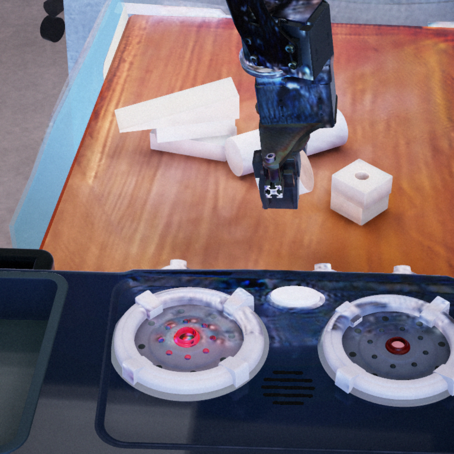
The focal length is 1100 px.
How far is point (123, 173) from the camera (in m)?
0.822
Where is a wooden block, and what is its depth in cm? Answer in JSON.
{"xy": [222, 126], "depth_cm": 82.9}
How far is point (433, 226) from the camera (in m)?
0.768
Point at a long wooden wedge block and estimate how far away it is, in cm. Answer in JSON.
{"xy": [188, 106], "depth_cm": 81.8}
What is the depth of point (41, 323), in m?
0.675
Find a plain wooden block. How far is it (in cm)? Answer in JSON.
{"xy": [368, 215], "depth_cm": 76.9}
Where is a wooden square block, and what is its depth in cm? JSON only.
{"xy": [365, 190], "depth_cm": 75.1}
